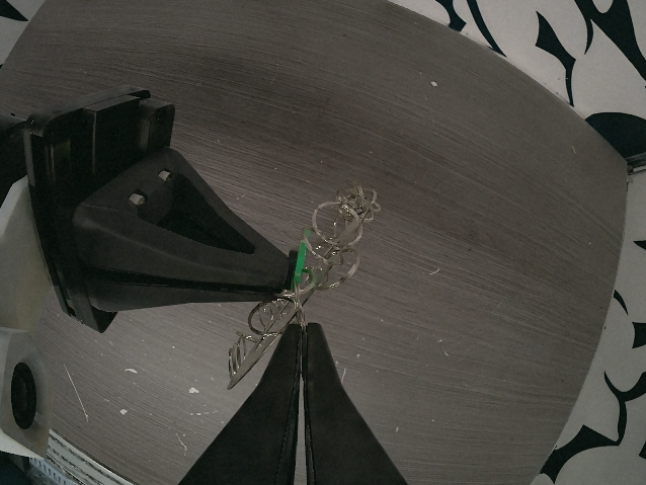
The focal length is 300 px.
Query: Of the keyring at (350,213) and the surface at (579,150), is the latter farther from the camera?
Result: yes
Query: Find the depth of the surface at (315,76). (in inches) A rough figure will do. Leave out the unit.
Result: 11
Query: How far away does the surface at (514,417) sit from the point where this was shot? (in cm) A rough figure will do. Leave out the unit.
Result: 29
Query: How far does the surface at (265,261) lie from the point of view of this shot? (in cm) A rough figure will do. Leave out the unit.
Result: 12
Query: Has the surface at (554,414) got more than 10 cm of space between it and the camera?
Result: yes
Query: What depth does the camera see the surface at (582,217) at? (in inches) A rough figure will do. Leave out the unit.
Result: 12
